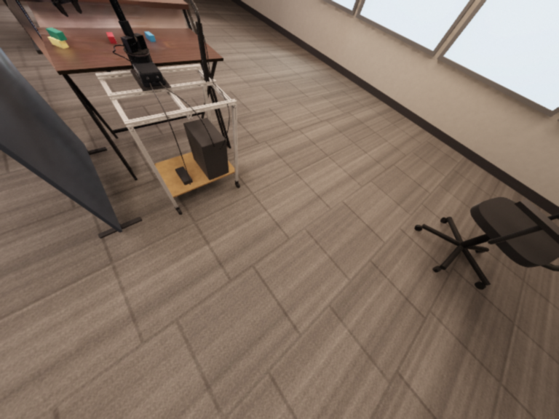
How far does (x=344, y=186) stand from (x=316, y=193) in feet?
1.10

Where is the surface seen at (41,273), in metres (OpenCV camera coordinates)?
(-1.309, 0.350, 0.964)

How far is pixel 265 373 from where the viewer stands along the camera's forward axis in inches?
36.22

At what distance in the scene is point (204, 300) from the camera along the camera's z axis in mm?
1036

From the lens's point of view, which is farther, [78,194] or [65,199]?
[65,199]

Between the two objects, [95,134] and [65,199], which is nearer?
[65,199]

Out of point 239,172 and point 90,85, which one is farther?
point 90,85

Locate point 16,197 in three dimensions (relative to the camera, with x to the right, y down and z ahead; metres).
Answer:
(-1.708, -0.078, 1.140)

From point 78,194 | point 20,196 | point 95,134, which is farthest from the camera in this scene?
point 95,134

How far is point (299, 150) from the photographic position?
75.07 inches

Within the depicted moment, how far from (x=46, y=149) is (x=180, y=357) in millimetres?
1163

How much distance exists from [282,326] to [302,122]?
2.14 m

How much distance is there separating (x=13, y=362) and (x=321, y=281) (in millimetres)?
1554

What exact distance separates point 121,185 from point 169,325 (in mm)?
1062

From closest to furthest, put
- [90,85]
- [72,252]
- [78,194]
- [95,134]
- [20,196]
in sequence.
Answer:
[78,194] → [72,252] → [20,196] → [95,134] → [90,85]

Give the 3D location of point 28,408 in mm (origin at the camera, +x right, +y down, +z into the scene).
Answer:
(-1042, 827, 730)

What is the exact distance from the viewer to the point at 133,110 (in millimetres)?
1751

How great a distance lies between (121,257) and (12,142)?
706 mm

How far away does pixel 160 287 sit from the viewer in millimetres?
1030

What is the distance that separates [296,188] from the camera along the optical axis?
1620mm

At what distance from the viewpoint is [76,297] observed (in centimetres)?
94.0

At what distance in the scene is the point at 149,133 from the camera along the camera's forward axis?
1.64 metres

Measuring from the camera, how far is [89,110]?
1.08 metres
